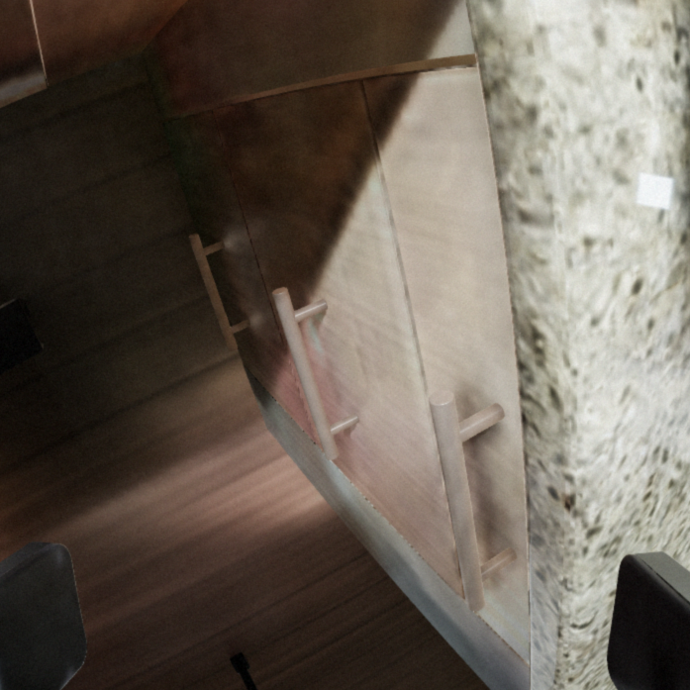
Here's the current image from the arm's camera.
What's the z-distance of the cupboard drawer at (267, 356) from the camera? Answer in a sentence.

Along the camera's viewing axis, the cupboard drawer at (267, 356) is 74.4 centimetres out.

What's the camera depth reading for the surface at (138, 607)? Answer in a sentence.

Relative to the camera, the surface at (138, 607) sits at a depth of 112.2 centimetres.

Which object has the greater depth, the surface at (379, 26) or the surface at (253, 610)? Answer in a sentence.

Of the two, the surface at (379, 26) and the surface at (253, 610), the farther is the surface at (253, 610).

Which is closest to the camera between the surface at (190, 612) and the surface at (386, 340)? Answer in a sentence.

Of the surface at (190, 612) and the surface at (386, 340), nearest the camera position is the surface at (386, 340).

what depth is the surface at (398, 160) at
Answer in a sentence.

The distance between the camera and the surface at (398, 160) comes out to 27.5 centimetres.

